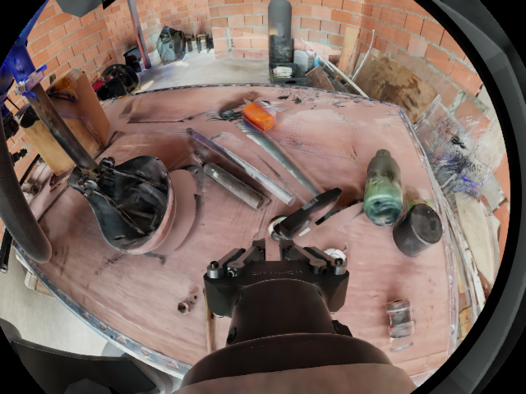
Question: The distance from the gripper fingertips to the green container at x=388, y=171 is what? (in inches) Return JSON.
Answer: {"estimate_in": 7.7}

Question: remaining TCP advance to point x=160, y=195? (in inches) Return JSON.
Answer: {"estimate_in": 1.4}

Question: How far above or below the gripper's pointing line does point x=160, y=195 sit in the in-hand camera? (in inches) Return JSON. Use signs: + is up.
Answer: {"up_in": 1.9}

Question: Estimate the straight-line distance from the gripper tips to point x=107, y=185. (in inches) Return JSON.
Answer: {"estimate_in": 10.5}

Question: How far apart sideways are the gripper tips and point x=143, y=162, and in what direction? (in inches) Return JSON. Use signs: + is left.
Answer: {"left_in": 7.3}

Question: Align with point x=160, y=195: left or right? Return JSON.
Answer: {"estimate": "left"}

